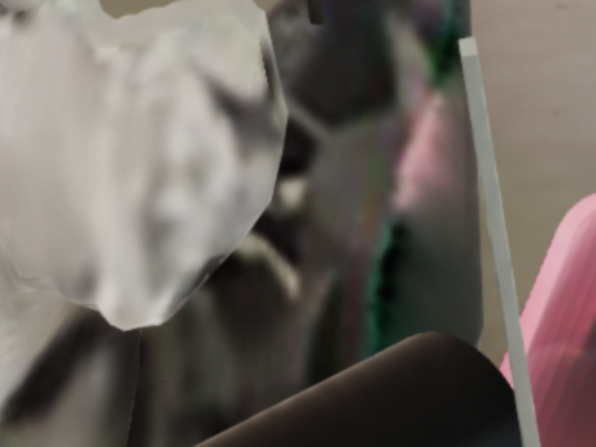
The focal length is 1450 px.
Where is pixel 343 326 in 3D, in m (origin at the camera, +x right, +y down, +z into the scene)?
(0.010, 0.021, 0.306)

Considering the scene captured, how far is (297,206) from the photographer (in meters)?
0.324

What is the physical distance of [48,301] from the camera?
11.51 inches

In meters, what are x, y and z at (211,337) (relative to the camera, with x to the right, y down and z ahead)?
(-0.018, 0.024, 0.308)

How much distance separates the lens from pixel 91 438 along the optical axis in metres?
0.281

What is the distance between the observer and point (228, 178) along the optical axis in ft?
0.944

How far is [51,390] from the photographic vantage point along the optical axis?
290mm

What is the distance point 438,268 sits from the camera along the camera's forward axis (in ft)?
1.044

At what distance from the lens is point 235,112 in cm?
29.9

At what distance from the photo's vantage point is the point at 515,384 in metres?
0.079

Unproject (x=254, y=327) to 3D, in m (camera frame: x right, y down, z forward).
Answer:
(-0.009, 0.022, 0.307)

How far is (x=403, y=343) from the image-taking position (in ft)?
0.333

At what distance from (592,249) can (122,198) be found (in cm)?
10.9

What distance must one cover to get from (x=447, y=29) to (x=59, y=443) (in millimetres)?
151

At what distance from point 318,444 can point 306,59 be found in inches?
10.64
